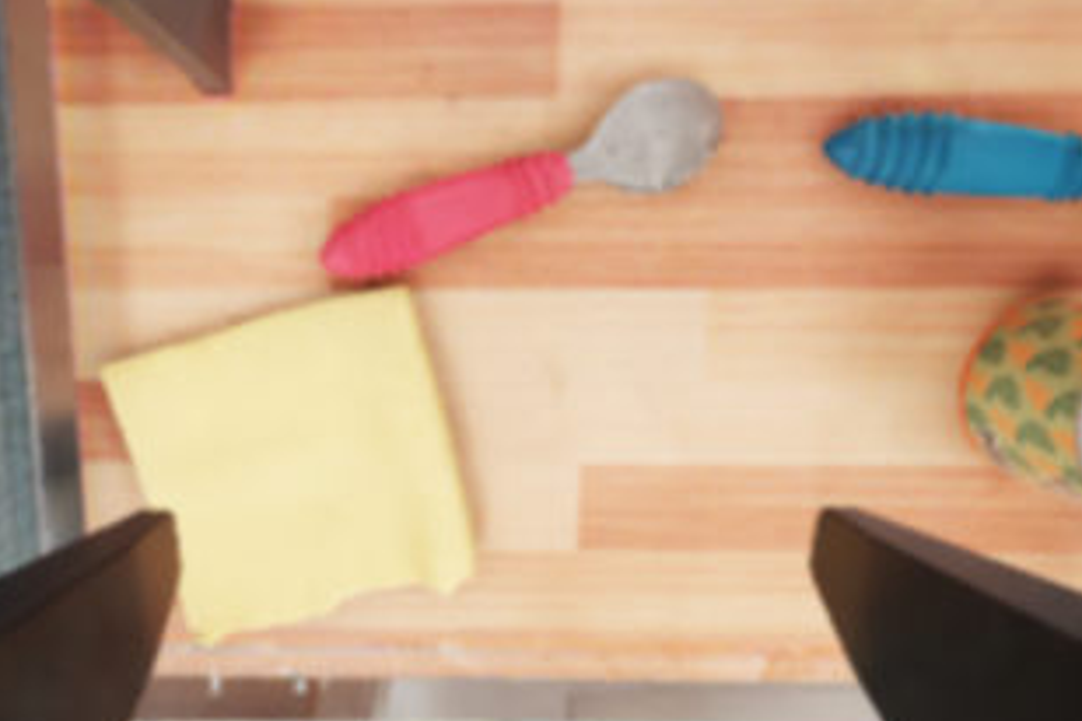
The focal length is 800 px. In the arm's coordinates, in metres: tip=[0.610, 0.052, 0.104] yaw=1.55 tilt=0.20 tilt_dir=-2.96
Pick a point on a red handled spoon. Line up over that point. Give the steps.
Red handled spoon: pixel (639, 127)
Spot straight below the gripper: (480, 378)
Gap right in the picture ≈ 0.047 m
Gap up in the picture ≈ 0.079 m
Picture right, in the arm's axes = (cos(yaw), sin(yaw)) = (cos(1.55), sin(1.55)) = (0.021, 1.000)
Picture up, in the arm's axes = (-sin(yaw), cos(yaw)) = (-1.000, 0.021)
Move = gap right × picture right + gap up × picture up = 0.047 × (0.021, 1.000) + 0.079 × (-1.000, 0.021) = (-0.078, 0.049) m
New position = tip + move = (0.610, 0.052) + (-0.078, 0.049) = (0.532, 0.101) m
Length of the move = √((-0.078)² + 0.049²) = 0.092 m
Lined up already (within 0.02 m)? 0.092 ≥ 0.02, so no
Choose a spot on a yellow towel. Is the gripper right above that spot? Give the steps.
Yellow towel: pixel (313, 414)
Spot straight below the gripper: (480, 378)
Gap right in the picture ≈ -0.057 m
Gap up in the picture ≈ -0.011 m
Picture right, in the arm's axes = (cos(yaw), sin(yaw)) = (cos(1.55), sin(1.55)) = (0.021, 1.000)
Picture up, in the arm's axes = (-sin(yaw), cos(yaw)) = (-1.000, 0.021)
Move = gap right × picture right + gap up × picture up = -0.057 × (0.021, 1.000) + (-0.011) × (-1.000, 0.021) = (0.010, -0.057) m
New position = tip + move = (0.610, 0.052) + (0.010, -0.057) = (0.620, -0.005) m
Length of the move = √(0.010² + (-0.057)²) = 0.058 m
Lined up (within 0.02 m)? 0.058 ≥ 0.02, so no
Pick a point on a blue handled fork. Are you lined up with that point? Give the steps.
Blue handled fork: pixel (905, 145)
Spot straight below the gripper: (480, 378)
Gap right in the picture ≈ 0.128 m
Gap up in the picture ≈ 0.073 m
Picture right, in the arm's axes = (cos(yaw), sin(yaw)) = (cos(1.55), sin(1.55)) = (0.021, 1.000)
Picture up, in the arm's axes = (-sin(yaw), cos(yaw)) = (-1.000, 0.021)
Move = gap right × picture right + gap up × picture up = 0.128 × (0.021, 1.000) + 0.073 × (-1.000, 0.021) = (-0.070, 0.130) m
New position = tip + move = (0.610, 0.052) + (-0.070, 0.130) = (0.540, 0.182) m
Length of the move = √((-0.070)² + 0.130²) = 0.148 m
Lined up (within 0.02 m)? 0.148 ≥ 0.02, so no
